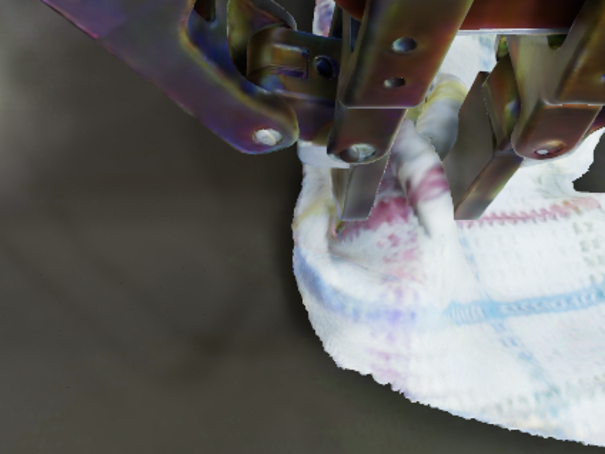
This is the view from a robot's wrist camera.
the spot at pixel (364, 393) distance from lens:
19.3 centimeters
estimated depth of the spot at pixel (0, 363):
17.8 centimeters
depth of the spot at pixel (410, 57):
9.3 centimeters
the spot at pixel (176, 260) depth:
20.0 centimeters
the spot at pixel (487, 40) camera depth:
19.9 centimeters
